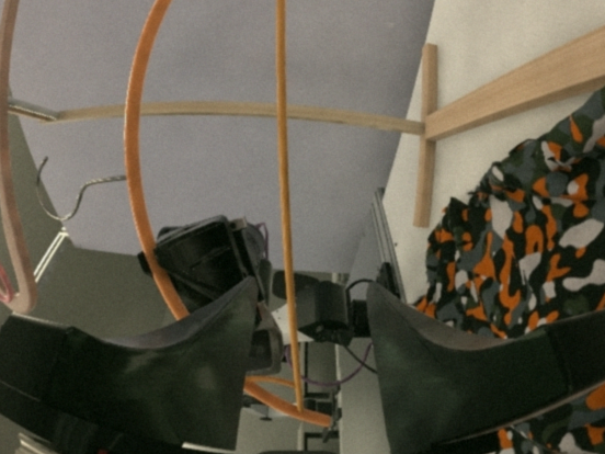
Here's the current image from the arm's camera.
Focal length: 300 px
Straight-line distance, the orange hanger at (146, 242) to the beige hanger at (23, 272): 84mm.
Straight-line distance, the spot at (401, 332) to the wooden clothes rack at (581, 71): 186mm.
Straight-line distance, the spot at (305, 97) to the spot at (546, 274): 482mm.
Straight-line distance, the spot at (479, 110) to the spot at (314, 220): 525mm.
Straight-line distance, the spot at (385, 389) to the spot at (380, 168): 567mm.
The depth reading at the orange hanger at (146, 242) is 171mm.
